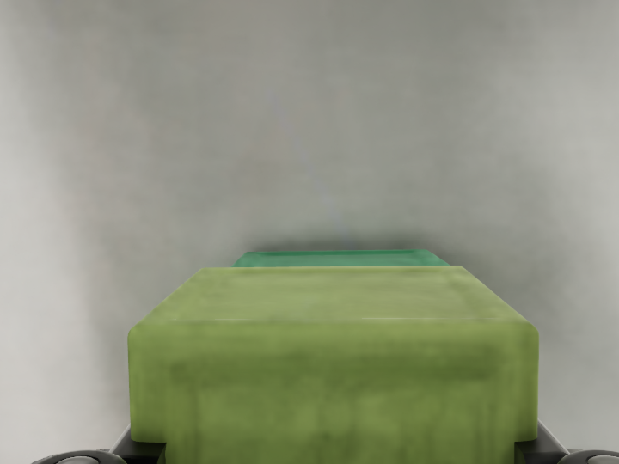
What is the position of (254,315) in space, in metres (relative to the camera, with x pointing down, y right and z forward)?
(0.012, -0.008, 0.103)

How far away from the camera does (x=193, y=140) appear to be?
0.681 ft

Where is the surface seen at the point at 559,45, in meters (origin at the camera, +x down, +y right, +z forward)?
(-0.052, 0.070, 0.203)

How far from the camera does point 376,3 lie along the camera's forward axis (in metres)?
0.203

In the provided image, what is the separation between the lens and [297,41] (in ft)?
0.671

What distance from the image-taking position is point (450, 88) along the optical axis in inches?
8.06

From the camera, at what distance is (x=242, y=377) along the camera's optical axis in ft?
0.312

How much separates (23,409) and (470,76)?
6.38 inches

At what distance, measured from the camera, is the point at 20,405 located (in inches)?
8.47

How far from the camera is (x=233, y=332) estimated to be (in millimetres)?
94

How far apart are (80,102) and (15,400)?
90 mm

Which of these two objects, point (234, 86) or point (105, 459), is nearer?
point (105, 459)

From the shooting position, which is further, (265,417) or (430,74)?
(430,74)

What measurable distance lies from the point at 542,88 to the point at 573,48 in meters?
0.014

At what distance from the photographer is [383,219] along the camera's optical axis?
0.683 feet

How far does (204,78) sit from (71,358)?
0.296 feet

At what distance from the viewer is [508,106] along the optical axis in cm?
20.5

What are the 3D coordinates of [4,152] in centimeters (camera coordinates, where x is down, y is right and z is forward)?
(-2.3, -8.7, 20.9)

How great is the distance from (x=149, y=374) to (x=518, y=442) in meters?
0.049

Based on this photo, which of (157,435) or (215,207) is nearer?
(157,435)

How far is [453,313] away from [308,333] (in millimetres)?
23
